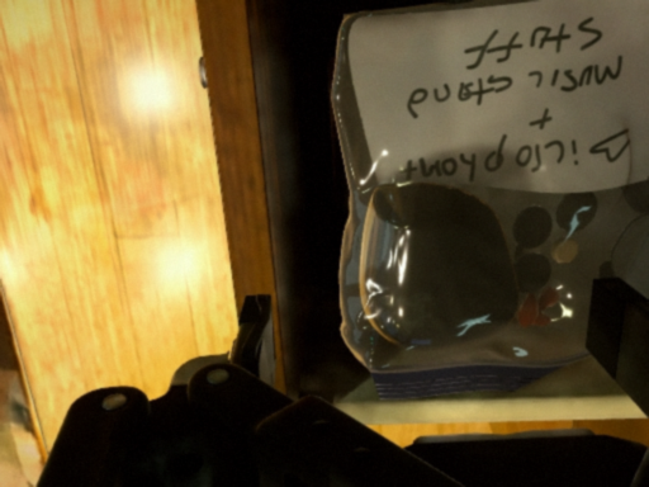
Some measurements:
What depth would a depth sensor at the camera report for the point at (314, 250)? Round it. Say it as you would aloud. thirty-five centimetres
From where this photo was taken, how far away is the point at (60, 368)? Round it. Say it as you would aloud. one hundred thirty-six centimetres
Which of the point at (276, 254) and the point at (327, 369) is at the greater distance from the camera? the point at (327, 369)
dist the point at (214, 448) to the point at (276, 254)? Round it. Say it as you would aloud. eleven centimetres
